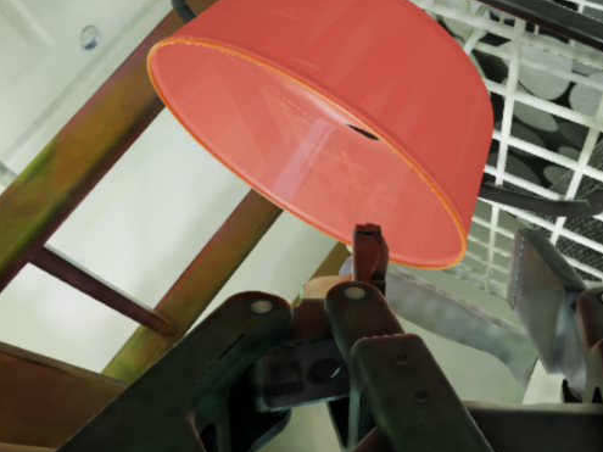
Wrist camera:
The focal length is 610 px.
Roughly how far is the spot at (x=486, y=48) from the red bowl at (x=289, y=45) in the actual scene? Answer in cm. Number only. 33.5
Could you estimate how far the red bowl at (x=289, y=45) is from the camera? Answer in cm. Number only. 15.2
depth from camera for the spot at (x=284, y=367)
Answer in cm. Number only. 11.7
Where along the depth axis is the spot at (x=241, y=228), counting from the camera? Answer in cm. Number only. 93.2
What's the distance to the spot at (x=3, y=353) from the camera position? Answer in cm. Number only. 54.9
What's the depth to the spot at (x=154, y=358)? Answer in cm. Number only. 88.0
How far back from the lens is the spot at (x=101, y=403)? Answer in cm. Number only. 72.6
